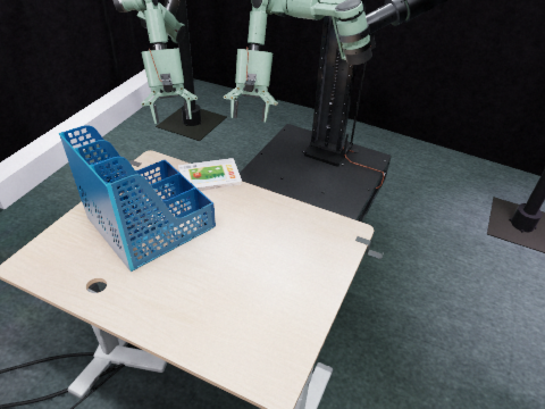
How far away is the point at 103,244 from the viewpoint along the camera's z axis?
47.10 inches

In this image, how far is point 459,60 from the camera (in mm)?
2409

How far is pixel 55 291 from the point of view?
1081 millimetres

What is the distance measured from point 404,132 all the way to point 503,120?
57.7 cm

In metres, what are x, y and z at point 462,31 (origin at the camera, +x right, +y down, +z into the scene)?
(1.005, -0.914, 2.309)

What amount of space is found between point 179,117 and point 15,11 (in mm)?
1029

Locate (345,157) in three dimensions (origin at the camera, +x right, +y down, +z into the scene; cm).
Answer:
(32.3, -20.7, 194.4)

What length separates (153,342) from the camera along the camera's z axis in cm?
98.6

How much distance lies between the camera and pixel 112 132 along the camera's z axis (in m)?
2.746

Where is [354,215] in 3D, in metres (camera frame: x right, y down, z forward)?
(0.316, 0.042, 1.695)

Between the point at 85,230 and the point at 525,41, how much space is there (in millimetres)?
2219

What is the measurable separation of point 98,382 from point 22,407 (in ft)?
0.775

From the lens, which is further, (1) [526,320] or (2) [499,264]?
(2) [499,264]

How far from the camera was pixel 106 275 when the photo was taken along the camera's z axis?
1120mm

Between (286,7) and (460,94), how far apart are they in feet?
5.617

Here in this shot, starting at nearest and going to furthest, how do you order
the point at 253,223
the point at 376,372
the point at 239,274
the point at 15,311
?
the point at 239,274
the point at 253,223
the point at 376,372
the point at 15,311

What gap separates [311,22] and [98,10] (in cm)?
121.5

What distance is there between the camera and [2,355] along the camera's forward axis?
5.410 feet

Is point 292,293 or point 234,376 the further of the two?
point 292,293

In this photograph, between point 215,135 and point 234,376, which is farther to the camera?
point 215,135

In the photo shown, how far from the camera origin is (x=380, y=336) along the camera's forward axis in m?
1.732

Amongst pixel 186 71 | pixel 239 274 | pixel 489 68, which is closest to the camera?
pixel 239 274

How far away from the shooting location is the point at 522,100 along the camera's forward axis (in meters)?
2.346
